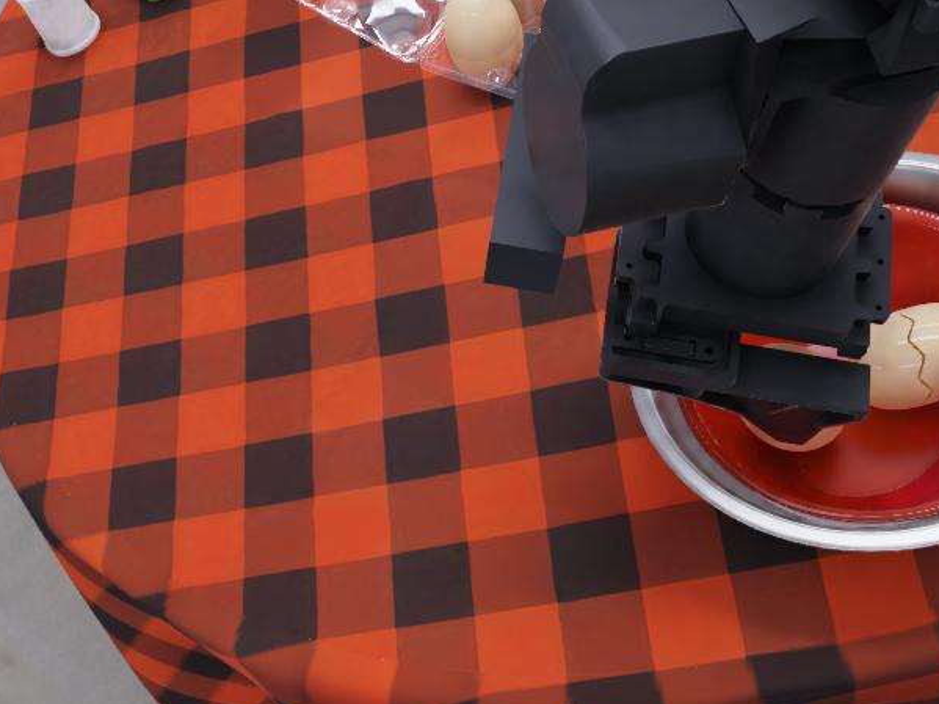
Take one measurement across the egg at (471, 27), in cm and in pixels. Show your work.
Physical size: about 4.3 cm
Edge pixels: (445, 36), (516, 13)
Size in the image = sqrt((516 - 445)^2 + (36 - 13)^2) = 75 px
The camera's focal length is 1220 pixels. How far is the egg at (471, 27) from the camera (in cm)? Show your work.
Distance = focal length * physical size / size in the image = 1220 * 4.3 / 75 = 69.9 cm
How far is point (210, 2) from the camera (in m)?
0.851
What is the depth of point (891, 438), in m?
0.563
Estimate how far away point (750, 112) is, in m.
0.334
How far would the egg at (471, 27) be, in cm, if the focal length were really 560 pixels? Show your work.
Distance = focal length * physical size / size in the image = 560 * 4.3 / 75 = 32.1 cm
